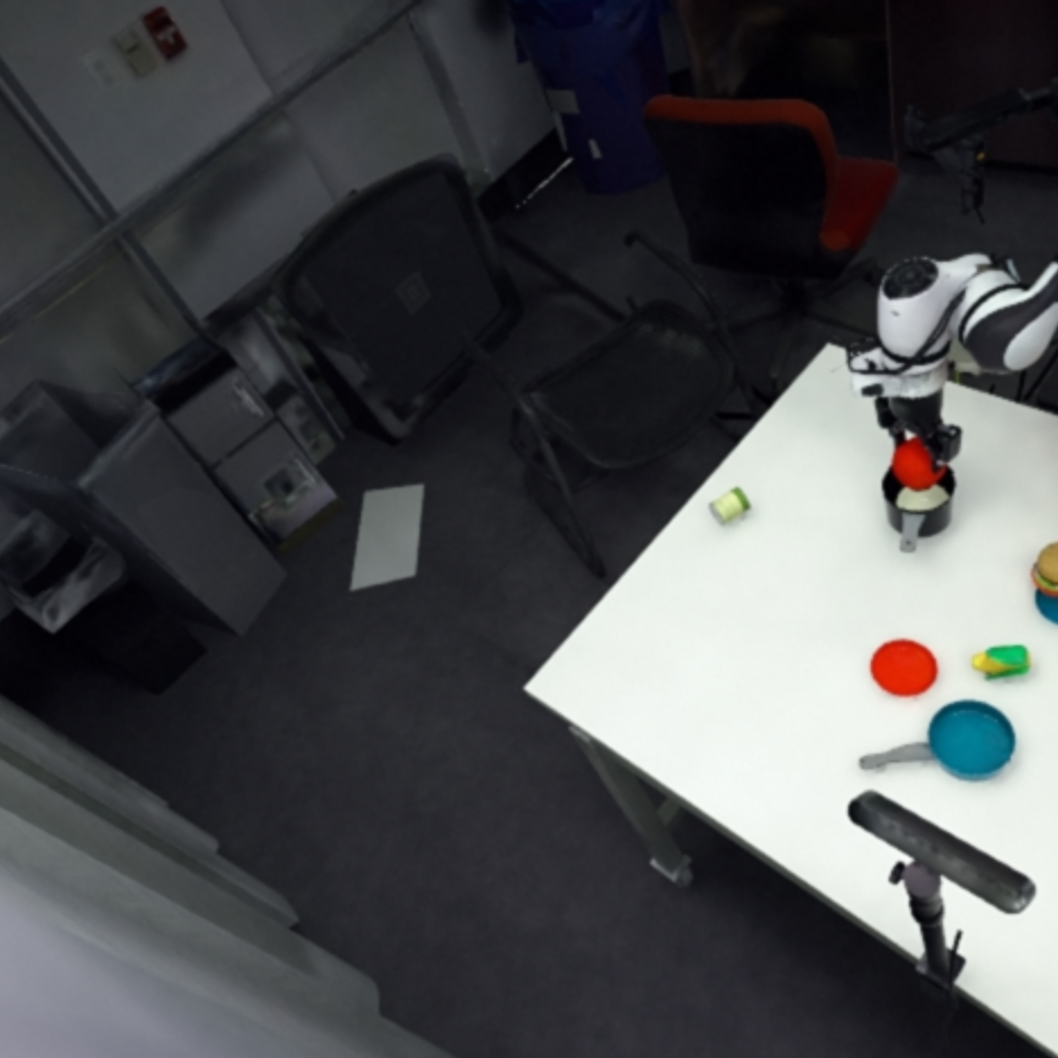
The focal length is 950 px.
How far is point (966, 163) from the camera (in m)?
1.496
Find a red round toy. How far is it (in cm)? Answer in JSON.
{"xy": [907, 456], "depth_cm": 144.2}
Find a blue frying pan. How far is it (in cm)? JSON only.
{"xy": [980, 754], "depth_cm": 131.1}
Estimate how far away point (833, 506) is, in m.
1.642
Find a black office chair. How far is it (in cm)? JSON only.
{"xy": [416, 287], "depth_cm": 271.8}
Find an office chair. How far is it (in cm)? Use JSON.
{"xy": [806, 217], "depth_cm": 243.4}
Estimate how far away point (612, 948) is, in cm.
203.6
